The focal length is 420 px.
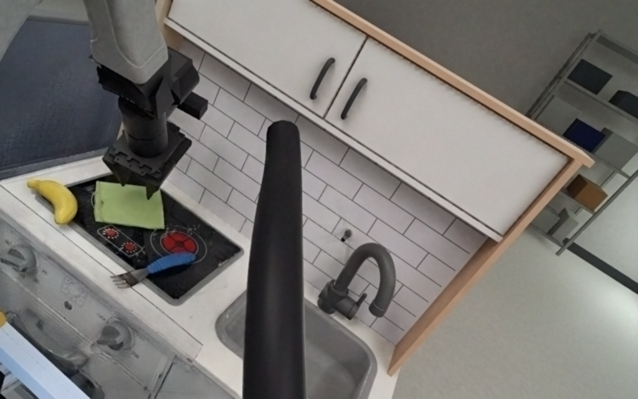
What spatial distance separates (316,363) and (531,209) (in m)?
0.427

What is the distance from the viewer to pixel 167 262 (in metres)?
0.619

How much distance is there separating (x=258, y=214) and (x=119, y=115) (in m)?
0.955

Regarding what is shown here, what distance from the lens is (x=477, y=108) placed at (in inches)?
20.74

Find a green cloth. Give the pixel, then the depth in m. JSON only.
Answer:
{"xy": [128, 204], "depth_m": 0.692}

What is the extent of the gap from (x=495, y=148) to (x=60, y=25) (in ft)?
2.287

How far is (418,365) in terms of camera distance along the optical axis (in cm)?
180.8

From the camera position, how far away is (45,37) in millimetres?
672

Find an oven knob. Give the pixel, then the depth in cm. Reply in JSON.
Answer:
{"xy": [119, 338], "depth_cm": 55.7}

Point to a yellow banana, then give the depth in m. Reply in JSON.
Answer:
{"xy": [63, 212], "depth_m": 0.592}

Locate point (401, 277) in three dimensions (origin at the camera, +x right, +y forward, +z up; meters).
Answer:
(0.139, 0.701, -0.131)

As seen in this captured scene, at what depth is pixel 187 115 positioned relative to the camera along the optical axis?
0.761 m

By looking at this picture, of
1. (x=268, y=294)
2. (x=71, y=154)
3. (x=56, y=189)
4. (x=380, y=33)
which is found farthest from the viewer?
(x=71, y=154)

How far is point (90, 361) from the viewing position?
62.4 centimetres

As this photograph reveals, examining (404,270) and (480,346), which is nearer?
(404,270)

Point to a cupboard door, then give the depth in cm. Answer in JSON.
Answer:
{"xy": [389, 85], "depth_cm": 55.7}

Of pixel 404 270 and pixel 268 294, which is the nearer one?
pixel 268 294

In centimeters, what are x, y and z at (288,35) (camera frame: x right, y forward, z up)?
(-4.3, 58.7, 23.0)

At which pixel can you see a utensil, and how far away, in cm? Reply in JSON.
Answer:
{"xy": [172, 260], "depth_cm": 62.4}

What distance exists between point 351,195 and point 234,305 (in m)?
0.253

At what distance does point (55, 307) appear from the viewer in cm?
62.0

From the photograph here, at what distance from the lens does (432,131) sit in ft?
1.819
